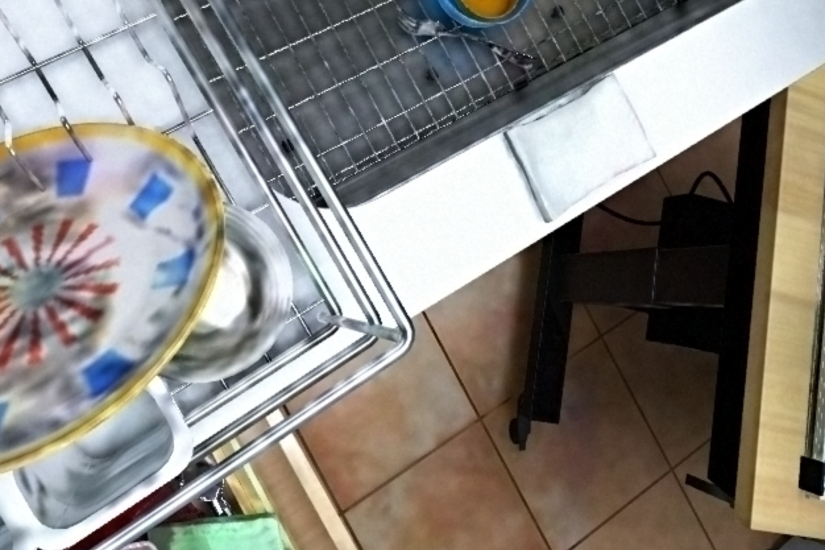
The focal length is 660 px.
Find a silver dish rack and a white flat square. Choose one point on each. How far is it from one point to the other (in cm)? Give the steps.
Silver dish rack: at (123, 538), depth ≈ 31.0 cm
White flat square: at (588, 149), depth ≈ 52.5 cm
Difference across the image ≈ 34.8 cm
Depth difference = 52.5 - 31.0 = 21.5 cm
Straight-line distance = √(difference across the image² + depth difference²) = √(34.8² + 21.5²) = 40.9 cm
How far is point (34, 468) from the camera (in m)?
0.326
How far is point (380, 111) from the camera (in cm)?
75.5
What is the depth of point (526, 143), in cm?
51.9
